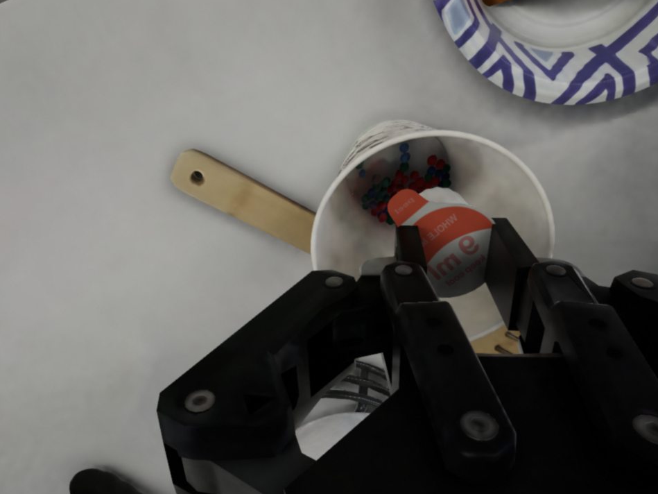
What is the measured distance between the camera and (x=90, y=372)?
34.6cm

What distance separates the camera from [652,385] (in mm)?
78

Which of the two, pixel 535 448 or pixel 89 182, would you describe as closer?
pixel 535 448

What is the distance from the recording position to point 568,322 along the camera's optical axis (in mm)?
94

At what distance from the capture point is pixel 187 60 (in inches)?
10.11

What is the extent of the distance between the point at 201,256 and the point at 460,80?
0.19 m

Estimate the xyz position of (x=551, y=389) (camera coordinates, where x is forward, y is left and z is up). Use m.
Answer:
(0.087, -0.041, -0.026)

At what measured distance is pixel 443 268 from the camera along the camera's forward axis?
0.16 m

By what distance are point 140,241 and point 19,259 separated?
3.24 inches

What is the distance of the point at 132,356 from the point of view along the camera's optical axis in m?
0.34

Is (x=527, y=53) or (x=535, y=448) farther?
(x=527, y=53)

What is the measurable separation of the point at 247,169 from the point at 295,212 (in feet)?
0.12

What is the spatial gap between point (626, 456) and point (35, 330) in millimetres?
363

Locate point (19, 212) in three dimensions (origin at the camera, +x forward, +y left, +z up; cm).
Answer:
(29.6, 19.2, 2.1)

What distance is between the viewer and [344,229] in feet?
0.77

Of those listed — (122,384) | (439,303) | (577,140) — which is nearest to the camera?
(439,303)

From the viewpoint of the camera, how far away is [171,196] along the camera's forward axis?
28.9cm
